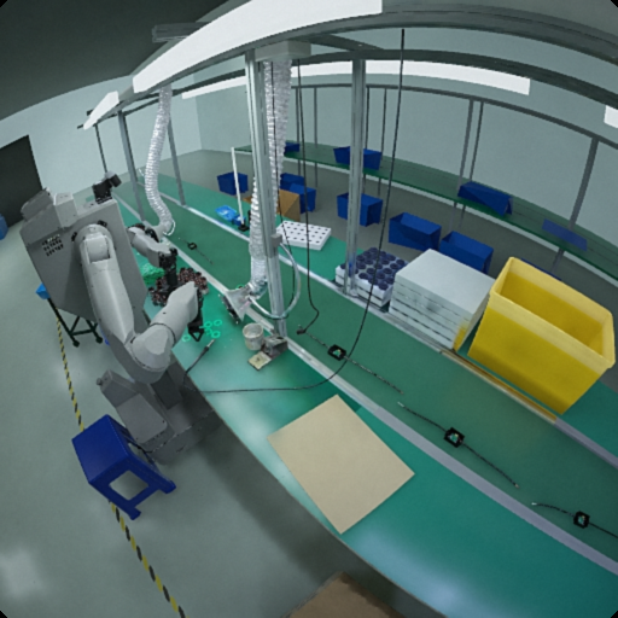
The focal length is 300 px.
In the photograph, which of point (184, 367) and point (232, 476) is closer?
point (184, 367)

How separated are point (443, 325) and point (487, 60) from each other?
3.304 ft

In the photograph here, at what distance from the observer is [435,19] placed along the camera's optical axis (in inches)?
11.20

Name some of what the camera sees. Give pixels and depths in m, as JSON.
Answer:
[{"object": "foam trays", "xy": [449, 302], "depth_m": 1.098}, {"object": "green conveyor belt", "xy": [468, 408], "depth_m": 0.980}, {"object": "metal post", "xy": [277, 302], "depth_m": 1.137}, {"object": "yellow crate", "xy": [542, 322], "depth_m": 0.813}, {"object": "beige sheet", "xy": [342, 479], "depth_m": 0.800}]

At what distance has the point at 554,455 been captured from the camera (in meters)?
0.762

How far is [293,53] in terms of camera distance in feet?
1.742

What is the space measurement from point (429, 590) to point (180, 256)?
2.121 meters

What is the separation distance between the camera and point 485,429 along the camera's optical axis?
35.58 inches

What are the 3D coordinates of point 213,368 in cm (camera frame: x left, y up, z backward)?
(38.8, -24.2, -114.6)

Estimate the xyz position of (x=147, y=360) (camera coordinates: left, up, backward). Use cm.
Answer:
(38.9, -12.4, -64.1)

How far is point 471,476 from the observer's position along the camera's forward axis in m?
0.764

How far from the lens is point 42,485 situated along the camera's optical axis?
1.206m

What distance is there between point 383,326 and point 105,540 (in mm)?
1990

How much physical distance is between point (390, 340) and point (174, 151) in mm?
2483

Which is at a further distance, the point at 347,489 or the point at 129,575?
the point at 129,575

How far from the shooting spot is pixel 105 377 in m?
1.210

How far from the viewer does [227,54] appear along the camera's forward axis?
25.18 inches

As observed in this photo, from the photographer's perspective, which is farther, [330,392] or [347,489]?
[330,392]
